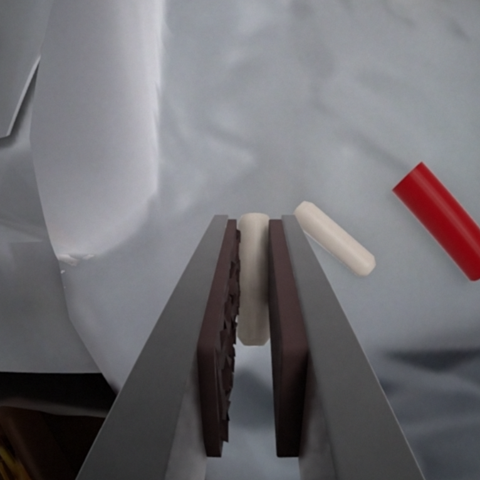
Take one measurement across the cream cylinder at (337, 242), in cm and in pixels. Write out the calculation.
True size: about 3.2 cm
Opposite edges: (297, 207), (371, 271)
Size in the image = sqrt((371 - 297)^2 + (271 - 207)^2) = 98 px
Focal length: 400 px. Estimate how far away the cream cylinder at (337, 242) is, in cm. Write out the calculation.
Distance = focal length * true size / size in the image = 400 * 3.2 / 98 = 13.1 cm
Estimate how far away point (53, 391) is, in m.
0.20
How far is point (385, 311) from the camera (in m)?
0.13
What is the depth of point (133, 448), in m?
0.03
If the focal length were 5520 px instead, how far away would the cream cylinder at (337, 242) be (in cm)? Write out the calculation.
Distance = focal length * true size / size in the image = 5520 * 3.2 / 98 = 180.2 cm
